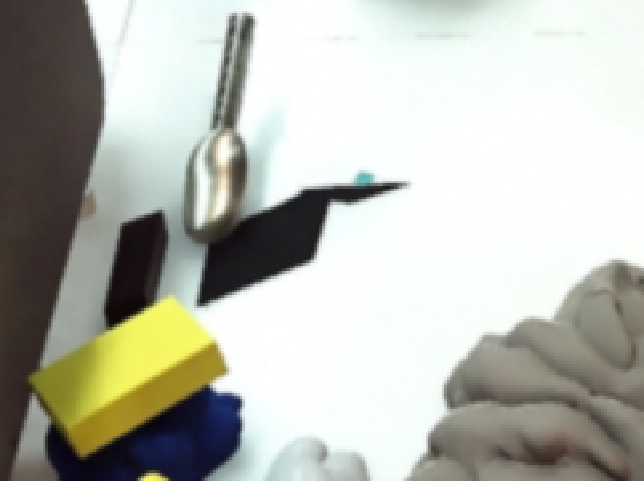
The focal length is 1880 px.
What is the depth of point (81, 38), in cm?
130.7
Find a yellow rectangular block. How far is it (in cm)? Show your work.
Position in the image: (166, 333)
Opposite edges: (50, 420), (207, 330)
Apparent span = sqrt((207 - 50)^2 + (420 - 330)^2) = 181 px
Real span: about 10.3 cm
Distance from the camera = focal length * real span / apparent span = 1880 * 10.3 / 181 = 107.0 cm
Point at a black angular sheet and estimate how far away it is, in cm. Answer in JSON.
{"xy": [232, 261], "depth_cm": 128.0}
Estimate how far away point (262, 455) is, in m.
1.158
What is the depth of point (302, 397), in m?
1.191
